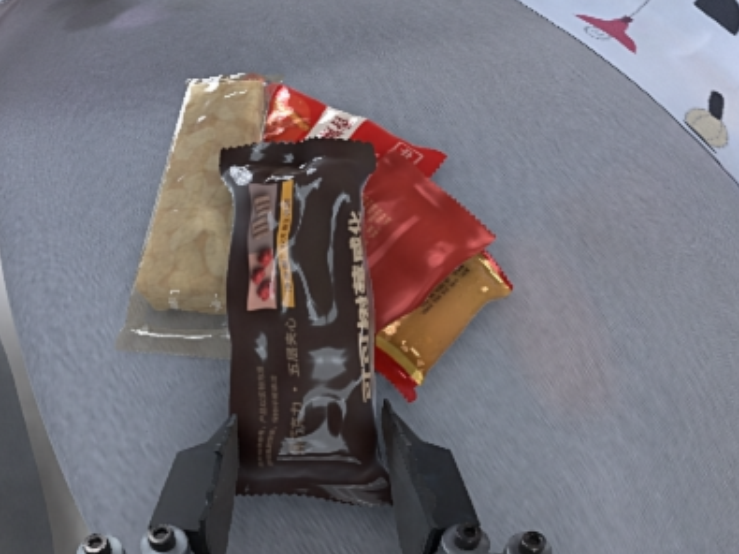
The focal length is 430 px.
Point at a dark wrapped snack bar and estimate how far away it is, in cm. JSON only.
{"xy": [326, 322], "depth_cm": 12.2}
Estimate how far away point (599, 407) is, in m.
0.144
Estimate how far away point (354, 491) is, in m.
0.121
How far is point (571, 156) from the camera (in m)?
0.206
